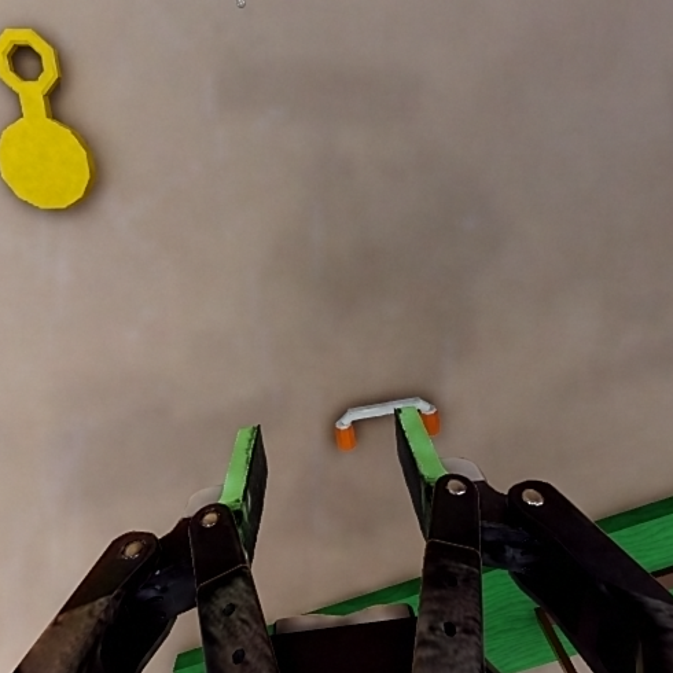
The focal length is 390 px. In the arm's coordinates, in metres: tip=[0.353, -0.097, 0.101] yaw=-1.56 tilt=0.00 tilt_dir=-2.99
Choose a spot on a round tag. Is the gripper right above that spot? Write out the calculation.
Round tag: at (37, 177)
Spot straight below the gripper: (324, 373)
Offset right in the picture ≈ -0.110 m
Offset up in the picture ≈ 0.111 m
Picture right, in the arm's axes = (cos(yaw), sin(yaw)) = (cos(-1.56), sin(-1.56)) = (0.011, -1.000)
Picture up, in the arm's axes = (-sin(yaw), cos(yaw)) = (1.000, 0.011)
Move = offset right × picture right + offset up × picture up = -0.110 × (0.011, -1.000) + 0.111 × (1.000, 0.011) = (0.110, 0.111) m
New position = tip + move = (0.353, -0.097) + (0.110, 0.111) = (0.463, 0.014) m
Distance to move = √(0.110² + 0.111²) = 0.156 m
Lined up (within 0.02 m)? 0.156 ≥ 0.02, so no
